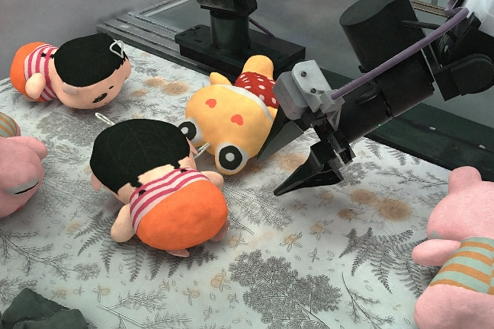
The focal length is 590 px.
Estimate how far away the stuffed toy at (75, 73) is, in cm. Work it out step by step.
True size ≈ 16.9 cm
Endpoints: (11, 83), (130, 66)
Size in the image = √((130 − 11)² + (83 − 66)²) = 120 px
Depth = focal length × true size / size in the image = 590 × 16.9 / 120 = 83.1 cm
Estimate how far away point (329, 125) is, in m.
0.593
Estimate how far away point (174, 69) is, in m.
0.970
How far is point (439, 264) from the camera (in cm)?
57.7
